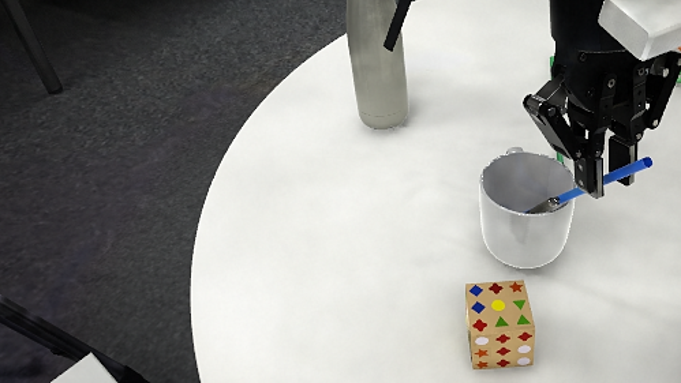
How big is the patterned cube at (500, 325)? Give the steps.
True size ≈ 7.4 cm
Opposite edges: (497, 282), (503, 367)
Size in pixels = √((503 - 497)² + (367 - 282)²) = 85 px
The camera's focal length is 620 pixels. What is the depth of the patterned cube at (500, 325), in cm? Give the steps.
Distance = focal length · true size / size in pixels = 620 · 7.4 / 85 = 54.0 cm
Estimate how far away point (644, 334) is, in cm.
56.6
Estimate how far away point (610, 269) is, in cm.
62.8
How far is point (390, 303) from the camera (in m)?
0.617
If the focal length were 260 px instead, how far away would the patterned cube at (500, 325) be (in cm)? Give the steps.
Distance = focal length · true size / size in pixels = 260 · 7.4 / 85 = 22.6 cm
